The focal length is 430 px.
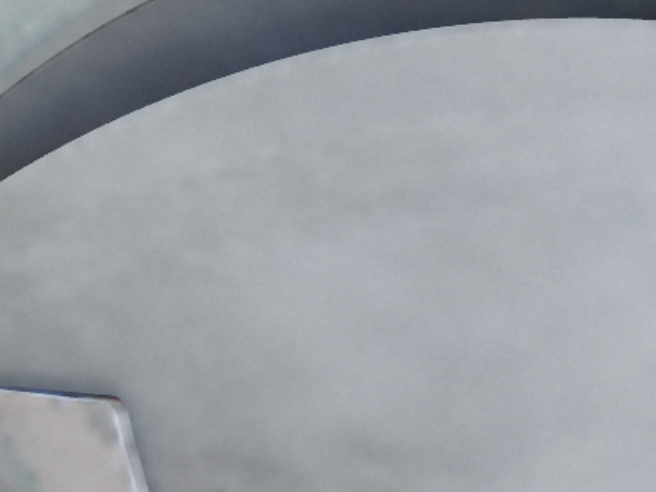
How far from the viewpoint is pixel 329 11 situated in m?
0.19

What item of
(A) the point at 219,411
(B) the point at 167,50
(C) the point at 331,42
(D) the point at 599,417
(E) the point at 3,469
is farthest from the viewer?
(C) the point at 331,42

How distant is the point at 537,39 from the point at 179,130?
0.10 m

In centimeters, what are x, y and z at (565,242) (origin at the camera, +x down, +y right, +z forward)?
(-0.2, 5.7, 9.4)

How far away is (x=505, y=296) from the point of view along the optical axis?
98 millimetres

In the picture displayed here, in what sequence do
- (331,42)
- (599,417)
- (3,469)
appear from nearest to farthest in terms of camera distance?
(599,417), (3,469), (331,42)

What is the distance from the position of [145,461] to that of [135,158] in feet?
0.31

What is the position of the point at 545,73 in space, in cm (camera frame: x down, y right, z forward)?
(-4.5, 5.1, 9.3)

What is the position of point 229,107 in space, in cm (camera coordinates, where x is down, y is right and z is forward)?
(-3.7, -2.8, 11.2)

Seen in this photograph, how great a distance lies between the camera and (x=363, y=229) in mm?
106

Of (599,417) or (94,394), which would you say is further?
(94,394)

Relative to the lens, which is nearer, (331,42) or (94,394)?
(94,394)

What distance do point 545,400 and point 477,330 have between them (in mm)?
26

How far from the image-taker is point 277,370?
0.366ft

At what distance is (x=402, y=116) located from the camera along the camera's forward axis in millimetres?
101

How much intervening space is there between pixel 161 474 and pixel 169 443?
0.01 meters

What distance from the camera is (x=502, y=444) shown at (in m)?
0.10

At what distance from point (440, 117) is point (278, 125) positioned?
0.133ft

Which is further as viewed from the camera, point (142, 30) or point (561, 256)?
point (142, 30)

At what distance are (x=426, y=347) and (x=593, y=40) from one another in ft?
0.30

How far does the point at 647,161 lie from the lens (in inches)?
3.45

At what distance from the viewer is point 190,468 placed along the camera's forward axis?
119 millimetres

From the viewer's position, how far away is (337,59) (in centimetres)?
10.5
